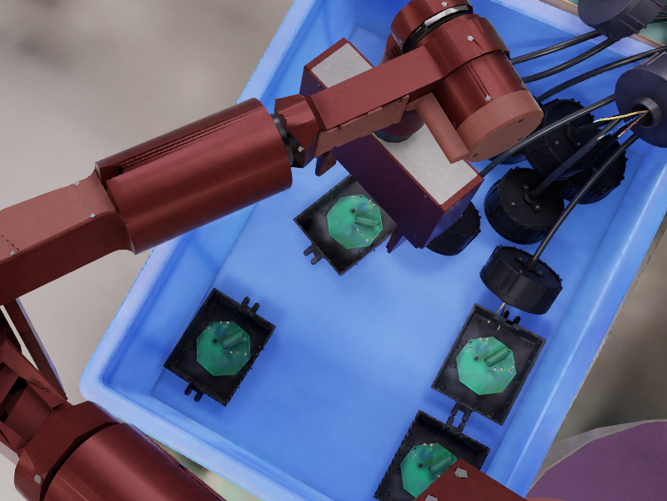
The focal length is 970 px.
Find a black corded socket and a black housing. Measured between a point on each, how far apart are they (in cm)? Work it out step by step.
Black corded socket: pixel (534, 208), depth: about 90.5 cm
Black housing: pixel (484, 375), depth: about 91.2 cm
Gap across the image: about 16.3 cm
Depth gap = 91.2 - 90.5 = 0.7 cm
Distance = sqrt(gap across the image^2 + depth gap^2) = sqrt(16.3^2 + 0.7^2) = 16.3 cm
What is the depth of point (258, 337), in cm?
95.0
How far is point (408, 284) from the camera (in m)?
0.946
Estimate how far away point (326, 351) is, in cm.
94.2
